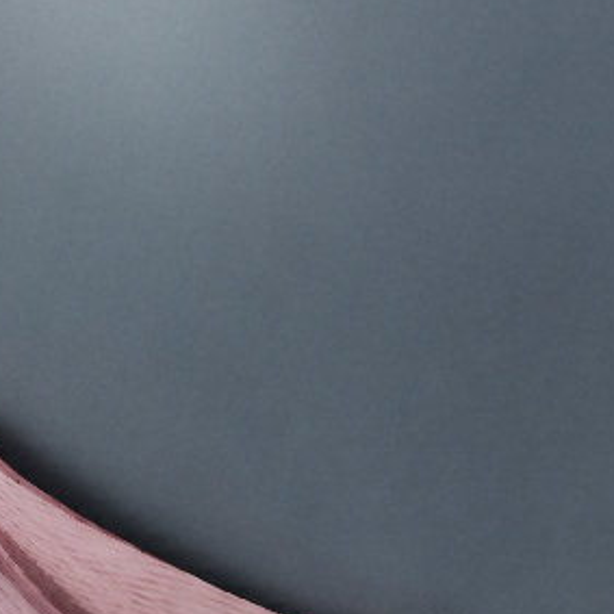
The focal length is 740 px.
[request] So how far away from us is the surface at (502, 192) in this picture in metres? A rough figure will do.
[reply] Approximately 0.19 m.
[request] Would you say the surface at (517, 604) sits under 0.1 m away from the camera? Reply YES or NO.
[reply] NO
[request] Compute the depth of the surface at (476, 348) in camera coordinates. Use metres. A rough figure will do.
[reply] Its depth is about 0.20 m.
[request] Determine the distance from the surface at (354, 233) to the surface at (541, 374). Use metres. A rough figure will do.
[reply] ~0.06 m
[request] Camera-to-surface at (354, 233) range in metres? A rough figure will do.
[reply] I'd say 0.20 m.
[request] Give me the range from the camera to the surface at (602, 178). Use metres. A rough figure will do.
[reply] It's roughly 0.18 m from the lens.
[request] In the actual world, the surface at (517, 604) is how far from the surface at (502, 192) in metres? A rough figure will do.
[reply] Close to 0.12 m.
